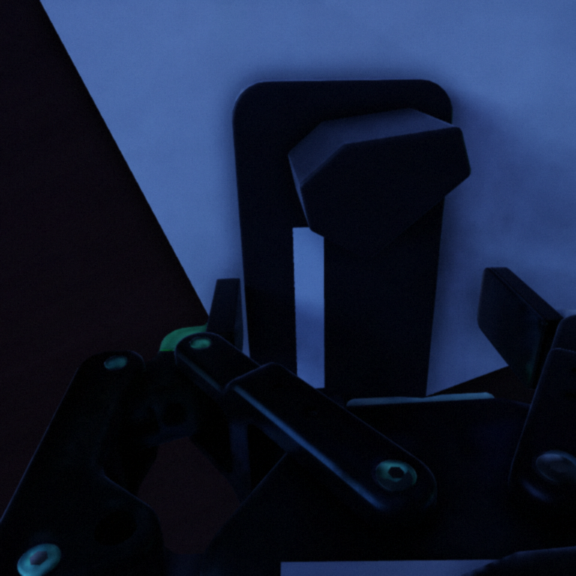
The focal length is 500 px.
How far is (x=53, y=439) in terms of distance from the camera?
89mm

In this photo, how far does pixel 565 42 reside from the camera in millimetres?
146

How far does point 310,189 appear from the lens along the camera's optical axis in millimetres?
108

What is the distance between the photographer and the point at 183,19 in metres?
0.136

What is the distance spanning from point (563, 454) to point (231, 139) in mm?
117

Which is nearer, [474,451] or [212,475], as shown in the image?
[474,451]

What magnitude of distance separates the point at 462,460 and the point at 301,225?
8.2 centimetres

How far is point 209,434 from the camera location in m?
0.122

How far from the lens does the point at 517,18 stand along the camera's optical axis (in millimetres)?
142

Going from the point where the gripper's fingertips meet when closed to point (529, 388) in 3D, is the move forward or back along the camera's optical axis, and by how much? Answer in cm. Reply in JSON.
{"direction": "back", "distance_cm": 3.8}

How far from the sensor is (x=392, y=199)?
111 mm

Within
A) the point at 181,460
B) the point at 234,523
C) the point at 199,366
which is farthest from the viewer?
the point at 181,460

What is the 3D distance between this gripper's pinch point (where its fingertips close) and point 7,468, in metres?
0.156

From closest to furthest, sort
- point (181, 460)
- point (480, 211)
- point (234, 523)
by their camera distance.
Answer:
1. point (234, 523)
2. point (480, 211)
3. point (181, 460)

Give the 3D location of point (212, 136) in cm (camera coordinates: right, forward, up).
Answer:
(-2.2, 14.9, 4.5)

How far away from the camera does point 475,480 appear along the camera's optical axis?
3.17 inches

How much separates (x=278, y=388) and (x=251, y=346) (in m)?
0.068

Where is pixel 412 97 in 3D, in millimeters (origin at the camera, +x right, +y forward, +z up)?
(33, 135, 51)

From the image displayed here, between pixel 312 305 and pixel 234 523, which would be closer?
pixel 234 523

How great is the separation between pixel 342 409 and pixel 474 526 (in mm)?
27

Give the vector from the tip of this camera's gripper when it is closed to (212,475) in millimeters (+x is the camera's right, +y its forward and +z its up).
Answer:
(-55, 38, -79)

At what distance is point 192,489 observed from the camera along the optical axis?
0.702 ft

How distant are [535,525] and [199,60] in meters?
0.133

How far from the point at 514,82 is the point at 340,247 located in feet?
0.233

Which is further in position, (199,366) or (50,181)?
(50,181)

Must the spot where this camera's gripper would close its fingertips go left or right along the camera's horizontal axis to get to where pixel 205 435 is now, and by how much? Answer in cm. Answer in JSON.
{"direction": "left", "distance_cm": 4.3}

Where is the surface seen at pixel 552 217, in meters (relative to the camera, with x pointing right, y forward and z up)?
(0.088, 0.168, 0.023)
